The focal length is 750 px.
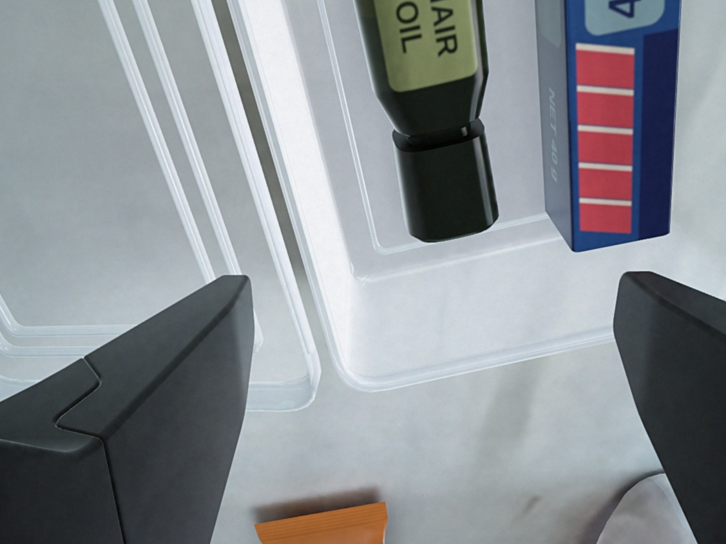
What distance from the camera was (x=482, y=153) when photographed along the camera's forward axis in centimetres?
17.1

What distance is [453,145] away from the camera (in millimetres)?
167

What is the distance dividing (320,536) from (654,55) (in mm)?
179

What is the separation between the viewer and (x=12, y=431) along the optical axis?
0.208 ft

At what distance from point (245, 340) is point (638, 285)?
0.055 metres

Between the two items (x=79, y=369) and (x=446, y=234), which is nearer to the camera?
(x=79, y=369)

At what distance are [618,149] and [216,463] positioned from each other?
0.118 m

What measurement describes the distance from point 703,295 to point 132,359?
71mm

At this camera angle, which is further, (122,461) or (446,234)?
(446,234)

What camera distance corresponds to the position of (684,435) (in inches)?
3.65

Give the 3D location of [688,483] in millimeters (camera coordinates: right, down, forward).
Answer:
(40, 26, 93)

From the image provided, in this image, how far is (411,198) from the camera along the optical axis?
17.6cm

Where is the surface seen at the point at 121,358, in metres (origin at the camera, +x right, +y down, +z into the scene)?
(-0.025, 0.009, 0.079)

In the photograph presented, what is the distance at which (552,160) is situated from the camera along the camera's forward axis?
18.3cm

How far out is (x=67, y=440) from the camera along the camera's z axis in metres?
0.062

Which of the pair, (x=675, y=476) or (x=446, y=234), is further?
(x=446, y=234)

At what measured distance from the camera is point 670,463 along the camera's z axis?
0.317 feet

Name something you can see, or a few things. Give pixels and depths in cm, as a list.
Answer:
- green bottle (402, 36): 15.3 cm
